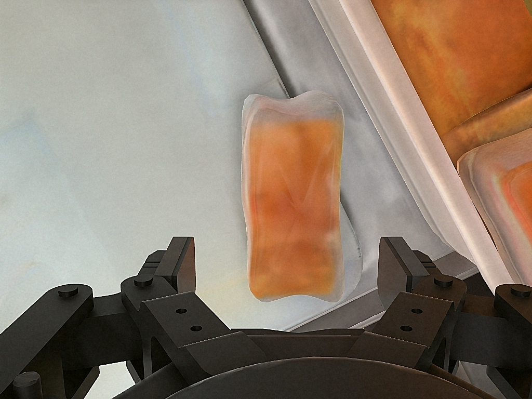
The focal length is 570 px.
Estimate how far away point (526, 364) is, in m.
0.145
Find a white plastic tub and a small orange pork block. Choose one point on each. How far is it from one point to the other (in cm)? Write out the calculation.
White plastic tub: pixel (427, 178), depth ~ 26.8 cm
Small orange pork block: pixel (287, 202), depth ~ 24.4 cm
Difference in the image plane ~ 6.8 cm
Depth difference = 26.8 - 24.4 = 2.4 cm
Total distance = sqrt(difference in the image plane**2 + depth difference**2) = sqrt(6.8**2 + 2.4**2) = 7.2 cm
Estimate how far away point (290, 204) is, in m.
0.245
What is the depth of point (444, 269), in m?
0.331
